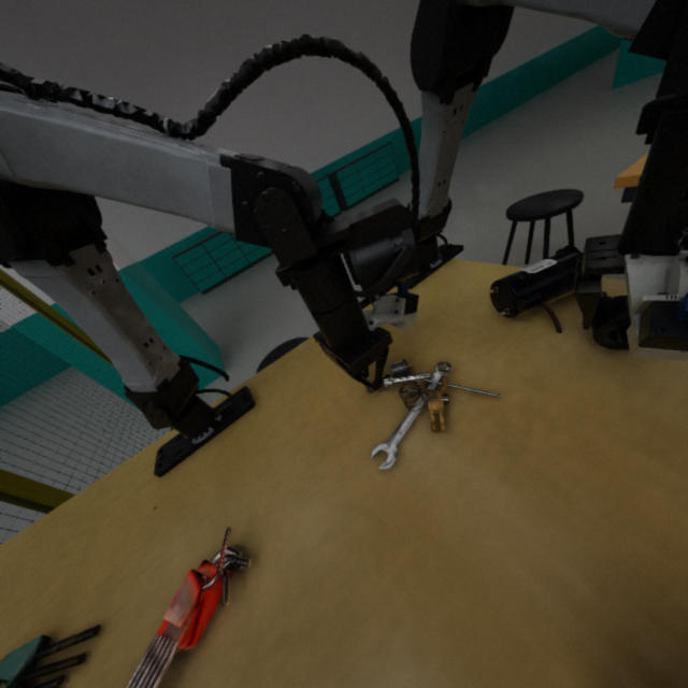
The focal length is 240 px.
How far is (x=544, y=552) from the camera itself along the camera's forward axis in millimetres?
187

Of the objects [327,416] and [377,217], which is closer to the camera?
[377,217]

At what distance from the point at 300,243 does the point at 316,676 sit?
34.4cm

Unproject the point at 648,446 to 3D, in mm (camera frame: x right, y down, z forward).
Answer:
(270, 91, 208)

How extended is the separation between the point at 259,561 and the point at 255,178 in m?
0.371

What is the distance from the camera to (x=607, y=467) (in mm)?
209

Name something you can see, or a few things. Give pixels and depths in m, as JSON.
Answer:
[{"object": "silver combination wrench", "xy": [391, 453], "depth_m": 0.283}, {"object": "black motor housing", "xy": [535, 290], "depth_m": 0.334}, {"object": "brown shift fork lever", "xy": [435, 397], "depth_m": 0.298}]

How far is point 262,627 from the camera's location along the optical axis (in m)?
0.217

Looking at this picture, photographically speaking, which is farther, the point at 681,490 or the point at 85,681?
the point at 85,681

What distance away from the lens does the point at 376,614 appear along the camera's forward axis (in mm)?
196

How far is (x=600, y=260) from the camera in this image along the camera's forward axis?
228 millimetres

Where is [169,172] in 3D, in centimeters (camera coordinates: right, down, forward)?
(-13.2, -13.0, 17.8)

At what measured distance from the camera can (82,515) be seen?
417 millimetres

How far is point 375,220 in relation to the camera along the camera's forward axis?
203mm

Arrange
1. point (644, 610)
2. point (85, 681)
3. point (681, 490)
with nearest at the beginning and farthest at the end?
1. point (644, 610)
2. point (681, 490)
3. point (85, 681)

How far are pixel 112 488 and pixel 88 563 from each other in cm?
12.8

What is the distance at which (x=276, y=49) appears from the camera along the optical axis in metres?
0.161

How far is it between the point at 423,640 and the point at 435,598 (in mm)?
26
